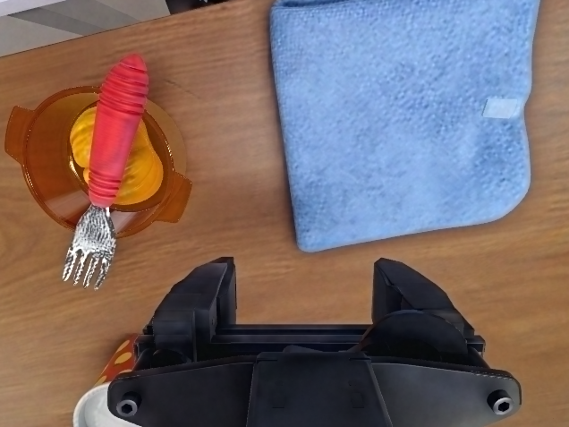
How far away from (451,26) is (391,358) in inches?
7.93

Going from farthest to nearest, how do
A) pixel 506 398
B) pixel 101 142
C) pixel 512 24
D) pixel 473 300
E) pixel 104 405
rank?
pixel 473 300, pixel 104 405, pixel 512 24, pixel 101 142, pixel 506 398

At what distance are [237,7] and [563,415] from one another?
37.3cm

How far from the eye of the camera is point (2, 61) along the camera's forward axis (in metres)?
0.25

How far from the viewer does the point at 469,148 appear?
0.25 m

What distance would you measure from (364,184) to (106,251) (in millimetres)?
160

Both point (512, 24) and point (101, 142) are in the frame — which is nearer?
point (101, 142)

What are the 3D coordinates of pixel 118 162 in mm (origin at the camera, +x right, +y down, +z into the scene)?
(-86, -26, 213)

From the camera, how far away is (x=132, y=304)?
298 mm

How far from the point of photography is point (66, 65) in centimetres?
25.3

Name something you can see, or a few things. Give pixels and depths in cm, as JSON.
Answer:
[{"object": "fork", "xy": [125, 90], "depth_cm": 20.3}]

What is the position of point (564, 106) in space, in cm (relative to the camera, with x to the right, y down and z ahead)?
(17.1, -6.6, 25.2)

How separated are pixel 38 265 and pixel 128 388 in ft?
0.77

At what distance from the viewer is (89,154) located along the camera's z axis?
235mm

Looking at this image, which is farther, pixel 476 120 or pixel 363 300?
pixel 363 300

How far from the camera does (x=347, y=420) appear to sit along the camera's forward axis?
78 millimetres

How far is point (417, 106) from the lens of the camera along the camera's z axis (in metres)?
0.24

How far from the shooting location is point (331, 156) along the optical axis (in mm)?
249
